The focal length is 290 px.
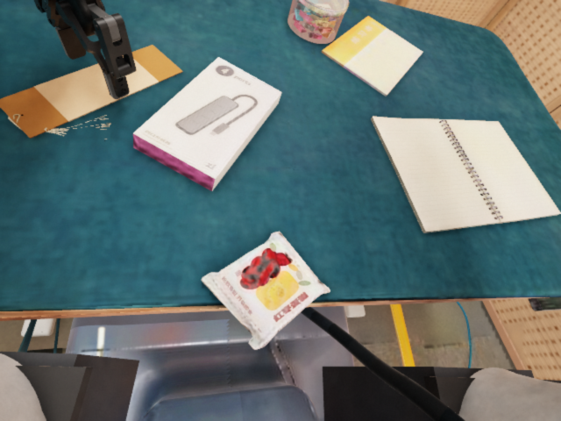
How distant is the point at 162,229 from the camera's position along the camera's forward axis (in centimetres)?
32.0

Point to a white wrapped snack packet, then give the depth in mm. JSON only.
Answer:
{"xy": [267, 274], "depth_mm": 298}

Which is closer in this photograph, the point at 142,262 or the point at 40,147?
the point at 142,262

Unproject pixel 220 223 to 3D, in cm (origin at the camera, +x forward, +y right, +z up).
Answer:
(34.0, -7.0, -1.5)

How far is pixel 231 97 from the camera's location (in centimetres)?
40.6

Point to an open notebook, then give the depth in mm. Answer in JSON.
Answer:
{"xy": [479, 191], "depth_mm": 472}

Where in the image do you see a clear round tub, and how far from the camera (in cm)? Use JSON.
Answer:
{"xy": [313, 24], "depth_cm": 52.8}

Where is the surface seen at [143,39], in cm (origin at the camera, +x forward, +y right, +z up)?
(44.6, -21.0, 26.1)

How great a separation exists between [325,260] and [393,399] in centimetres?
21.5

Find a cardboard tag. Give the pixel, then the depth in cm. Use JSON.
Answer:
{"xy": [55, 99], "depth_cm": 35.7}

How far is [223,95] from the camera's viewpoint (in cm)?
40.4

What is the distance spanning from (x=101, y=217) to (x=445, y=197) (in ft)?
1.525

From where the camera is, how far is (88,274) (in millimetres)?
281

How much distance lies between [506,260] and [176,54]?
1.912 ft

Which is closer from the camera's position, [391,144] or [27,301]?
[27,301]

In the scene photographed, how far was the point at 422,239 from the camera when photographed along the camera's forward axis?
406 mm

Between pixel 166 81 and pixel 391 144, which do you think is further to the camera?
pixel 391 144

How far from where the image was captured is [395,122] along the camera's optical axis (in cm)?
50.0

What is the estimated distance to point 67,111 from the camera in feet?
1.159

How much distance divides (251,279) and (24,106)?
33.6cm

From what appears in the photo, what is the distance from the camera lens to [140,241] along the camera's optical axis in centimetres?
30.8
